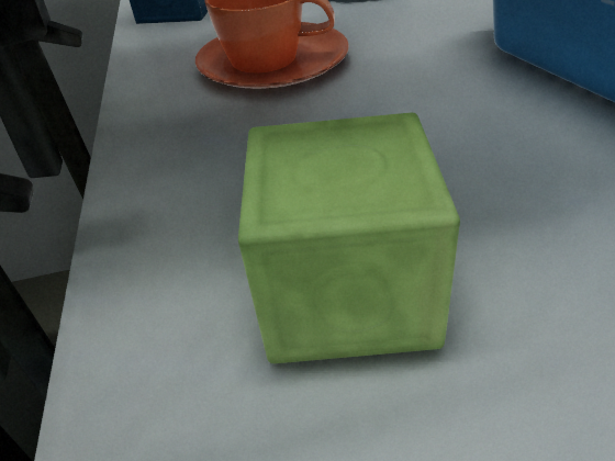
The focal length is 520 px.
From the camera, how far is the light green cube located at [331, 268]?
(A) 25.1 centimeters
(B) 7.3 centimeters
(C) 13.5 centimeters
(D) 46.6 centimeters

C

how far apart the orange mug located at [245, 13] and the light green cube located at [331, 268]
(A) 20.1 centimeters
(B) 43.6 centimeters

A

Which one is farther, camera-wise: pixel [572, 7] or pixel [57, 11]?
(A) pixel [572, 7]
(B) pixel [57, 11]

B

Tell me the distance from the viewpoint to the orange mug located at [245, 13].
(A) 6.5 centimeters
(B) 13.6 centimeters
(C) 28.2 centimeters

C

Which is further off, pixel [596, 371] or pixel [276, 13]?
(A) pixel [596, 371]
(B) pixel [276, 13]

B

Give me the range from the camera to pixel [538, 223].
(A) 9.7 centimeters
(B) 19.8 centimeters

B

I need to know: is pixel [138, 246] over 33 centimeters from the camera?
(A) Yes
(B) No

B

